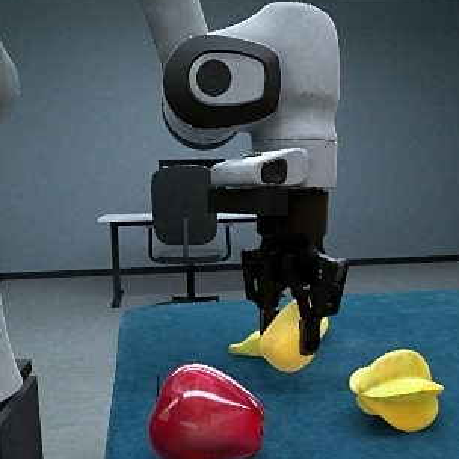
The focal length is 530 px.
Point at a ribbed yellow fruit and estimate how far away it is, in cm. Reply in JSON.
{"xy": [403, 384], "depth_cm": 45.2}
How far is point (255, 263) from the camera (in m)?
0.602
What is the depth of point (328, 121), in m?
0.519
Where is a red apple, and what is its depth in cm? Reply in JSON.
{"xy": [200, 399], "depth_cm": 37.9}
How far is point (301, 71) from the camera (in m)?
0.497
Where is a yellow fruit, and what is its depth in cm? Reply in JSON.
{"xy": [287, 331], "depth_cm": 54.7}
